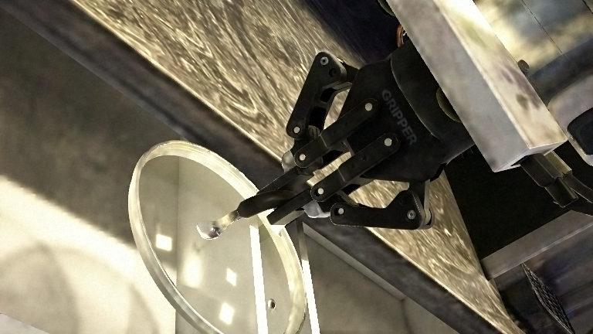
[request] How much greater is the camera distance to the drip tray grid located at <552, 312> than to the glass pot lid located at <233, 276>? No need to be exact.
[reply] 18 inches
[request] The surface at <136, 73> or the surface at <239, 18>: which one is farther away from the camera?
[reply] the surface at <239, 18>
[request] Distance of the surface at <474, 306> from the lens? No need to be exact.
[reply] 31 inches
